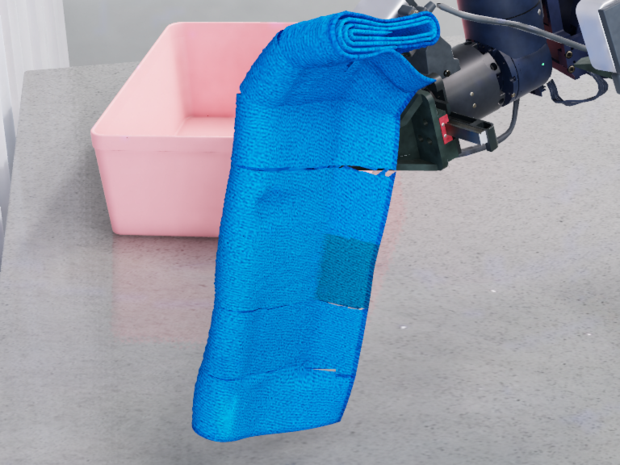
camera-to-point at (x=458, y=184) distance - 2.03 meters
depth reading for the point at (x=136, y=131) - 2.06 meters
Distance (the blue towel at pixel (x=270, y=299), the point at (x=251, y=216)) - 0.07 meters
Distance (the point at (x=136, y=131), the point at (x=315, y=165)) - 0.57 meters
